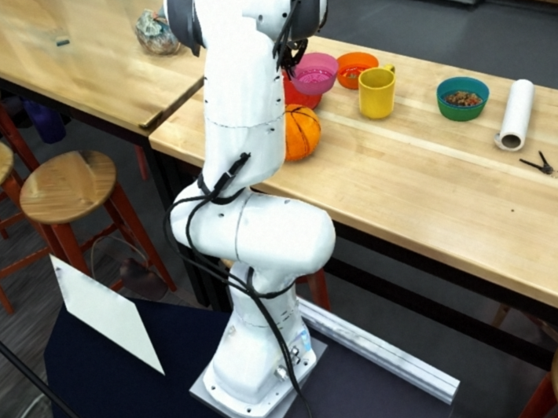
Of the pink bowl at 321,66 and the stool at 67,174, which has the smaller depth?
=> The pink bowl.
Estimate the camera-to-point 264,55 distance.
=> Roughly 2.3 feet.
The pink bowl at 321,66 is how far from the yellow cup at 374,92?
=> Roughly 0.5 feet.
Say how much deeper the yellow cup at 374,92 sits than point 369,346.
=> Roughly 1.1 feet.
